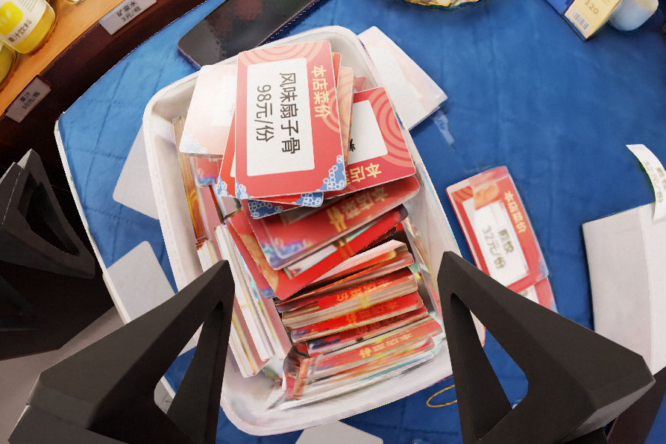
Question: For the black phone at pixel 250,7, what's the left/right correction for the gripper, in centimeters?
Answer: 7.7 to the left

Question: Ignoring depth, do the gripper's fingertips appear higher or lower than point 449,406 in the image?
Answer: Higher

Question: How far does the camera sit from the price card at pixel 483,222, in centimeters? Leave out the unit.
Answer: 23.3

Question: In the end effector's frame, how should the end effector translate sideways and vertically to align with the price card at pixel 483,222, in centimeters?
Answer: 11.6 to the right / 5.7 down

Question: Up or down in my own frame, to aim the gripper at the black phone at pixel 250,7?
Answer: up

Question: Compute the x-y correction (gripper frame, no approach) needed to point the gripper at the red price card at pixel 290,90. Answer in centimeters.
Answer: 2.2 to the left / 4.0 up

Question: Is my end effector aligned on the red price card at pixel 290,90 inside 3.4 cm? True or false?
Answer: False

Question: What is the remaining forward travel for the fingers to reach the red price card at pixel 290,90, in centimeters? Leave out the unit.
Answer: 9.1

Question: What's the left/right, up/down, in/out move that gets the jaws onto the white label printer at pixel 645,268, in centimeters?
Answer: 22.2 to the right / 4.2 down / 2.3 forward

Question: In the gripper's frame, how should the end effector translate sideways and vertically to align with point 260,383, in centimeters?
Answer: 4.6 to the left / 12.8 down

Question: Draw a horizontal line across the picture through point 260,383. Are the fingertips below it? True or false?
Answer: False

